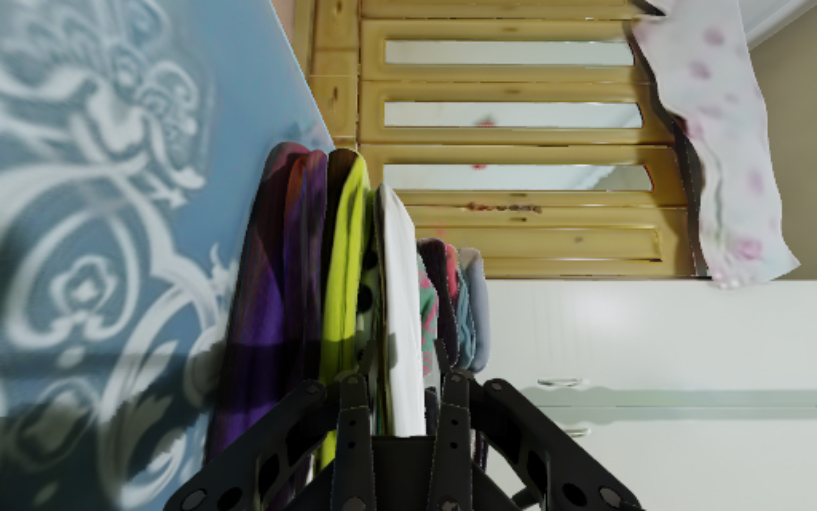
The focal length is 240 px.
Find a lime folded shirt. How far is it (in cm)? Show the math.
Pixel: (350, 240)
Edge pixels: (321, 265), (360, 268)
Span in the image = √((360 - 321)² + (268 - 265)²) = 39 px
Actual span ≈ 2.8 cm
Depth = focal length · actual span / span in the image = 240 · 2.8 / 39 = 17.2 cm
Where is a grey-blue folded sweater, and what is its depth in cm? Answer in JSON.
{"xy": [476, 355], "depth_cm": 62.4}
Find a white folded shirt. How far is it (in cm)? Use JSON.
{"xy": [398, 316], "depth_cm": 18.6}
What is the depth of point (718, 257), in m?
0.945
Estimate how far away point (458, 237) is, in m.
0.988
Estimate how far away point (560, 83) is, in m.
1.086
